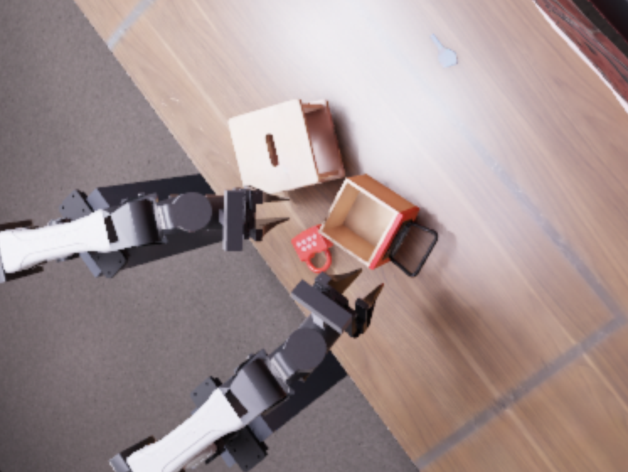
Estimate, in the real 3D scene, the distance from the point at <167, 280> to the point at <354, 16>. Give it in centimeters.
160 cm
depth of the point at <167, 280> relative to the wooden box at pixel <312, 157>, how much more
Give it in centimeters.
143 cm
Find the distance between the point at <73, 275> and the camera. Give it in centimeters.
294 cm
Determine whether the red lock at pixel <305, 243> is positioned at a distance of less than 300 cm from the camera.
yes
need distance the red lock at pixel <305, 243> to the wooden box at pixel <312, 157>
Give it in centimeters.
20 cm
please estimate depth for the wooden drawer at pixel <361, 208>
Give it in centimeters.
140 cm
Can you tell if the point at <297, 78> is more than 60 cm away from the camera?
yes
